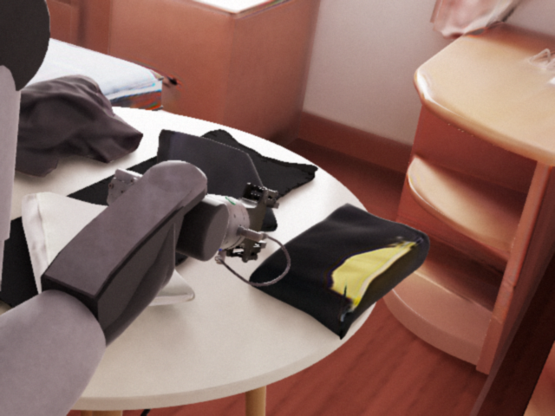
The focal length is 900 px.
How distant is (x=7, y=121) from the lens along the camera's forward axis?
580 millimetres

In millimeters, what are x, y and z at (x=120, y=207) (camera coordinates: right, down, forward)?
(-134, 0, 773)

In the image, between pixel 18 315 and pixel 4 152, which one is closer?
pixel 4 152

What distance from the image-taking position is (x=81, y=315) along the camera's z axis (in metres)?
0.699

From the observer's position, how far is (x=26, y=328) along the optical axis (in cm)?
66.7

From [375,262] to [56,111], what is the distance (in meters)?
0.557

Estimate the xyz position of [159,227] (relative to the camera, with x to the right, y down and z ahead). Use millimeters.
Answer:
(-100, 17, 763)

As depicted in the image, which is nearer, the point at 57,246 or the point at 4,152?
the point at 4,152

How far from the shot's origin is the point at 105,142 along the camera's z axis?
1438mm

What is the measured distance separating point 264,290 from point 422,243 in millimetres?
240

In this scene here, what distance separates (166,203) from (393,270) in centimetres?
46.6

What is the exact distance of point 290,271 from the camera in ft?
3.761

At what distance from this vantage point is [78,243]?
734mm

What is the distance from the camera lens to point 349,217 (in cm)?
129.2

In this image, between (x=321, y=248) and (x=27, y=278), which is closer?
(x=27, y=278)

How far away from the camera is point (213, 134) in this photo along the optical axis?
1.562 meters

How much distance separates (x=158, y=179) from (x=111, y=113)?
2.275ft
